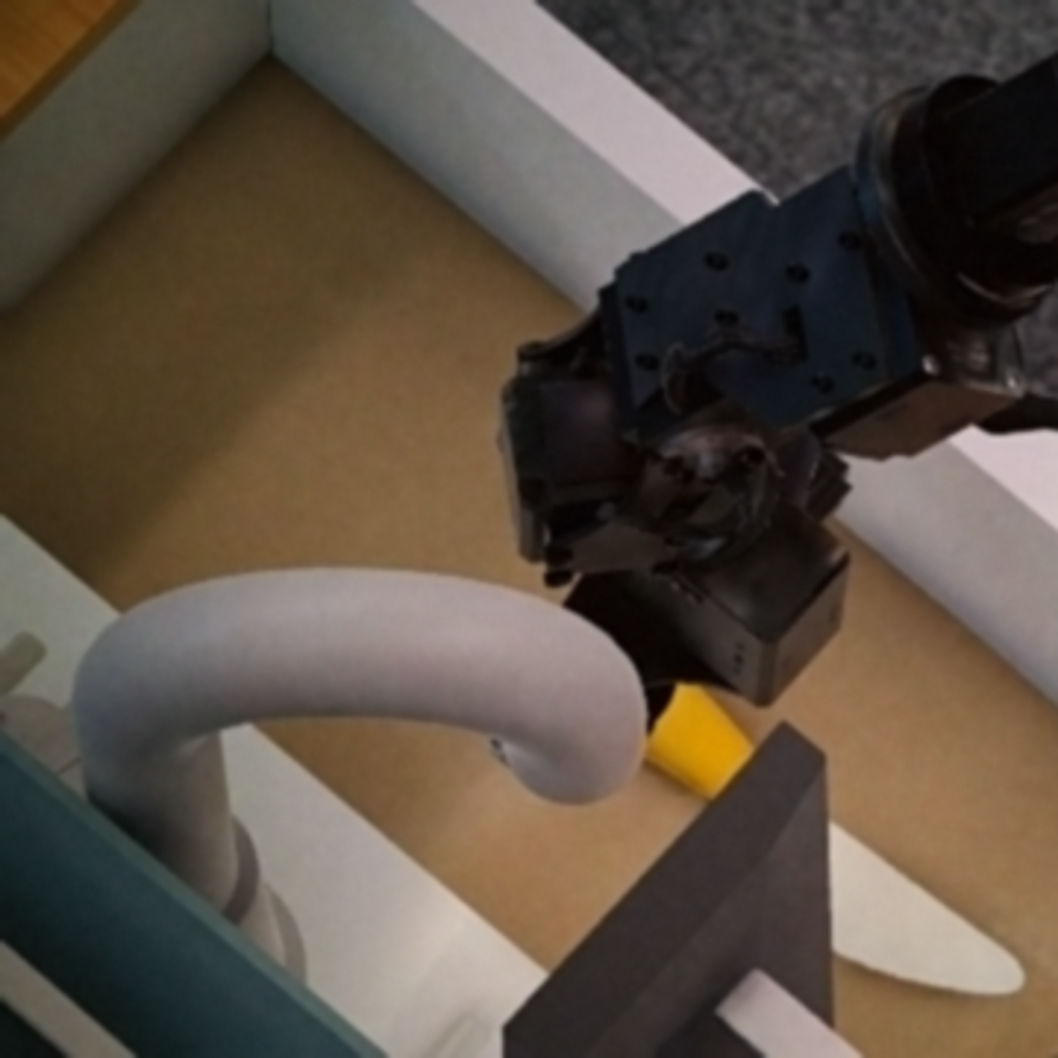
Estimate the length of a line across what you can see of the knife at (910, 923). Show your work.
Physical size ≈ 2.0 cm
Edge pixels: (878, 969), (931, 896)
Apparent size = √((931 − 878)² + (969 − 896)²) = 90 px
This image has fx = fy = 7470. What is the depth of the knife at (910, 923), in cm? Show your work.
Depth = focal length × physical size ÷ apparent size = 7470 × 2.0 ÷ 90 = 166.0 cm
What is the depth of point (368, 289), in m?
1.684
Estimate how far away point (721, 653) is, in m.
1.517
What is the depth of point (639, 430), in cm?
142.5
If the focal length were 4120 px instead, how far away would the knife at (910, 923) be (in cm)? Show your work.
Depth = focal length × physical size ÷ apparent size = 4120 × 2.0 ÷ 90 = 91.6 cm
